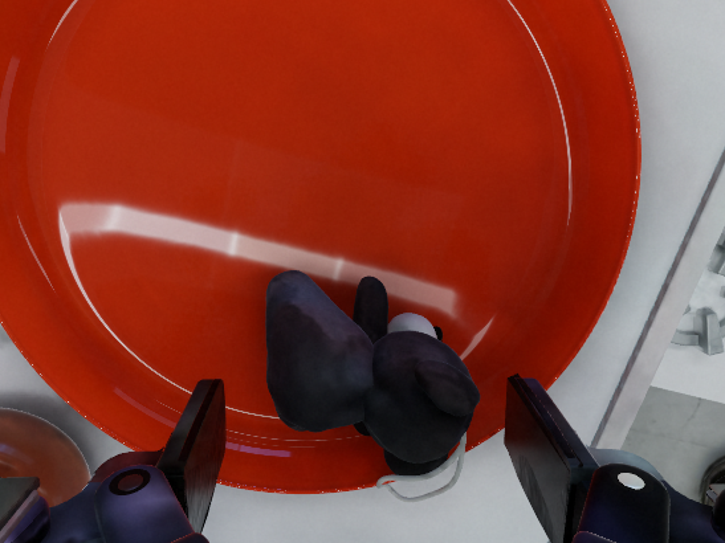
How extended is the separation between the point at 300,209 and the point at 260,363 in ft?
0.175

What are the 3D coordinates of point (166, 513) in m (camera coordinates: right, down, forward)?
(-0.032, 0.039, 0.083)

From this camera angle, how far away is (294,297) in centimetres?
14.3

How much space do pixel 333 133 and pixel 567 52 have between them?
0.068m

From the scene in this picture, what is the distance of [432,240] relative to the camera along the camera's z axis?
15.8 centimetres

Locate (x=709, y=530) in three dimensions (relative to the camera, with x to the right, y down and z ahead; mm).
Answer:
(59, 44, 92)

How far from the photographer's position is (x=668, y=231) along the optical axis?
16.6 centimetres

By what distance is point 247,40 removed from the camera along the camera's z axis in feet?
0.454

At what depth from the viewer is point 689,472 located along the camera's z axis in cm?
121.0

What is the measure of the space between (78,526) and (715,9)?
198 millimetres

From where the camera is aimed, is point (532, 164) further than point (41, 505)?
Yes

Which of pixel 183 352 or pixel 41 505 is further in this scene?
pixel 183 352

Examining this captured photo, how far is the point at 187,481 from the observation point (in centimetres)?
10.0

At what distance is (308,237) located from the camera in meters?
0.155

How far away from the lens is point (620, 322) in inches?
6.86

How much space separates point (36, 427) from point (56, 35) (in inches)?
4.78

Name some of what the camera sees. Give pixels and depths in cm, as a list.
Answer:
- dark toy (423, 383): 12.6 cm
